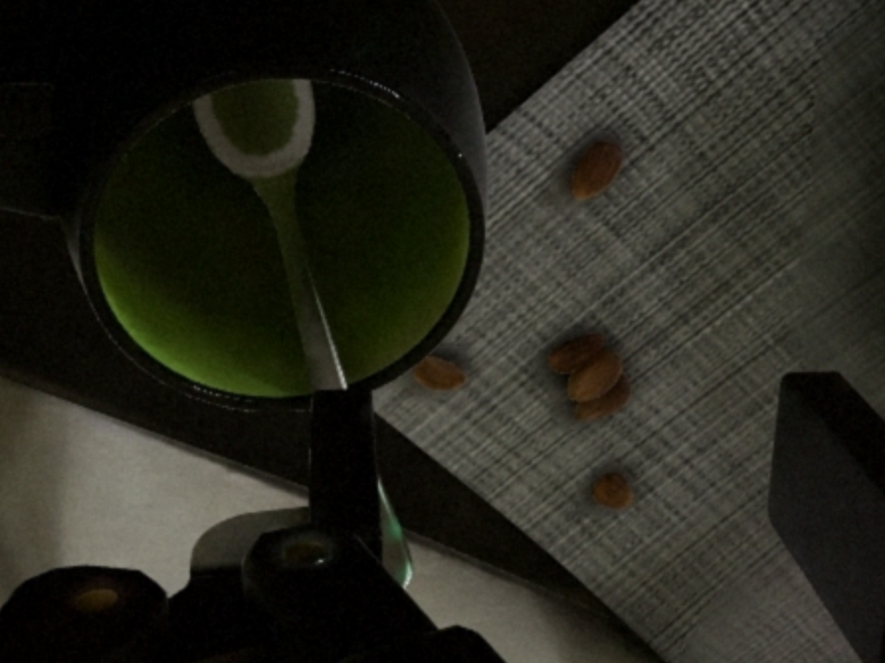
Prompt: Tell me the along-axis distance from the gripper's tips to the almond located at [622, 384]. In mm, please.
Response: around 262 mm

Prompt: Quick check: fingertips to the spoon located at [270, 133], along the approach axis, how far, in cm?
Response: around 19.4 cm

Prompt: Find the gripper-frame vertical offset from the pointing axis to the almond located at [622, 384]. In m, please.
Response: 0.109 m down

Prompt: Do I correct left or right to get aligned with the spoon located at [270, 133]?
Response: left

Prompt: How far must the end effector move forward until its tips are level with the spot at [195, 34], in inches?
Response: around 4.9 in

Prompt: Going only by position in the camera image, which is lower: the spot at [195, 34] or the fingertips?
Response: the fingertips

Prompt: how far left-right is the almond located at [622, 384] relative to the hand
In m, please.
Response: 0.072 m to the right

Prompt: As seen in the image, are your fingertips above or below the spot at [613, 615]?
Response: above

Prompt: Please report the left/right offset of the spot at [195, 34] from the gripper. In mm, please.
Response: 55 mm to the left

